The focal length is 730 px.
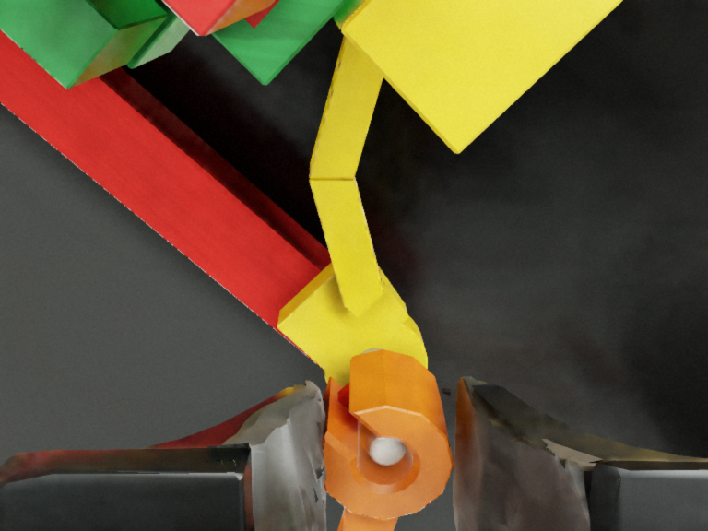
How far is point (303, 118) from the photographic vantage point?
170 mm

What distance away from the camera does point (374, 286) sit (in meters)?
0.127

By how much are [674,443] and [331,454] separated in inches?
5.19

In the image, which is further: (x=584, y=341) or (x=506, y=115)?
(x=584, y=341)

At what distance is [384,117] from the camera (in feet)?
0.556

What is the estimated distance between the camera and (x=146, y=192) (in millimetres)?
152

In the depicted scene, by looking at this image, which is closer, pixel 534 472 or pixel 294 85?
pixel 534 472

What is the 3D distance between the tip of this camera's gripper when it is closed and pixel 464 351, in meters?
0.073

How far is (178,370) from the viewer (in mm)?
198

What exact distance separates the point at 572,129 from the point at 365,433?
0.093 meters

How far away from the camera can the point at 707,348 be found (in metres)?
0.189

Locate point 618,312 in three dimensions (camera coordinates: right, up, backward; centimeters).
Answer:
(6.8, -1.2, -18.6)

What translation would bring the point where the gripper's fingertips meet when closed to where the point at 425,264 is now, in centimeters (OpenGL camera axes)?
(1.3, 3.2, -6.0)

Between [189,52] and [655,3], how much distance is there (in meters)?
0.104

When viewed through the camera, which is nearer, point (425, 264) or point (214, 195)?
point (214, 195)

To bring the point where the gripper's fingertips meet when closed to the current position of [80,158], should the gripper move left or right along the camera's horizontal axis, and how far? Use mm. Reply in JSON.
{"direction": "left", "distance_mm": 61}

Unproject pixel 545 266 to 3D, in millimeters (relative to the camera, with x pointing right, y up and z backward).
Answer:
(48, 0, -182)

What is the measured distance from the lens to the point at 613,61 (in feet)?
0.534

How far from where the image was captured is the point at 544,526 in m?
0.080

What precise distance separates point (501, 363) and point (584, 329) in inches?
0.91

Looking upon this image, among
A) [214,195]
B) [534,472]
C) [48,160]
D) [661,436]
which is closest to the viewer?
[534,472]

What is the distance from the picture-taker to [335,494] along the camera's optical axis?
11.1 cm

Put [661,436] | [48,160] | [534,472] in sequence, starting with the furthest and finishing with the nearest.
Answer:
[661,436], [48,160], [534,472]

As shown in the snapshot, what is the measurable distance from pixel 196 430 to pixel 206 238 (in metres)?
0.073

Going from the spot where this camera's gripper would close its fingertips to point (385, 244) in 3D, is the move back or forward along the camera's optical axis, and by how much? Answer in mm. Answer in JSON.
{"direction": "forward", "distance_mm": 58}

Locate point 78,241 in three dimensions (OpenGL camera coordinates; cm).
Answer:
(-7.0, 0.6, -18.4)

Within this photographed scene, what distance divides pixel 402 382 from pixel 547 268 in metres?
0.082
